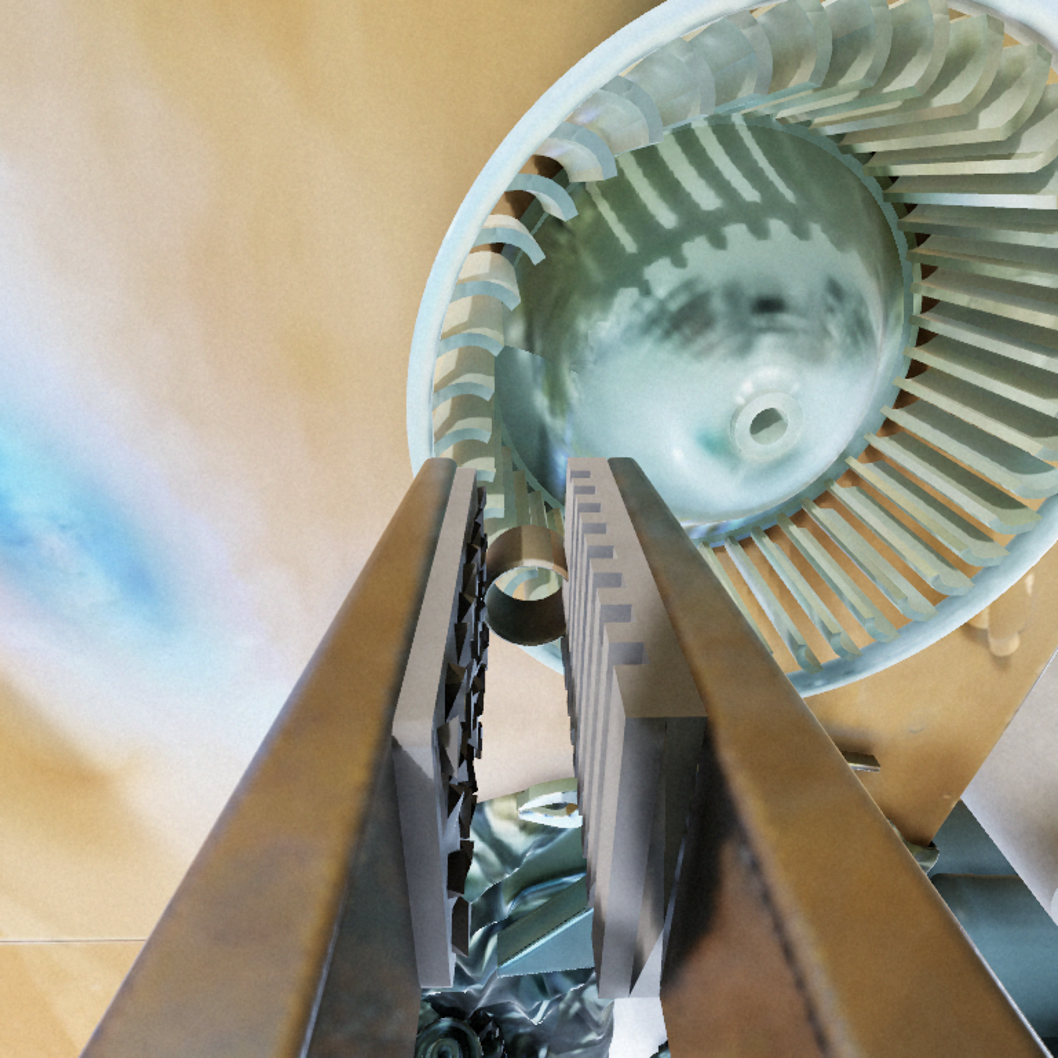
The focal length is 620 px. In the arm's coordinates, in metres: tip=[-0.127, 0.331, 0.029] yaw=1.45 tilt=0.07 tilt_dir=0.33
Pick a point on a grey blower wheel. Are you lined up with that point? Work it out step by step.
Grey blower wheel: pixel (672, 229)
Where the gripper would land: (509, 335)
Offset right in the picture: about 0.038 m
Offset up in the picture: about 0.028 m
Picture right, in the arm's axes = (cos(yaw), sin(yaw)) = (cos(1.45), sin(1.45)) = (0.121, 0.993)
Picture up, in the arm's axes = (-sin(yaw), cos(yaw)) = (-0.993, 0.121)
Move = offset right * picture right + offset up * picture up = 0.038 * (0.121, 0.993) + 0.028 * (-0.993, 0.121) = (-0.023, 0.041) m
New position = tip + move = (-0.127, 0.331) + (-0.023, 0.041) = (-0.150, 0.372) m
Length of the move = sqrt((-0.023)^2 + 0.041^2) = 0.047 m
Lined up (within 0.02 m)? 0.047 >= 0.02, so no
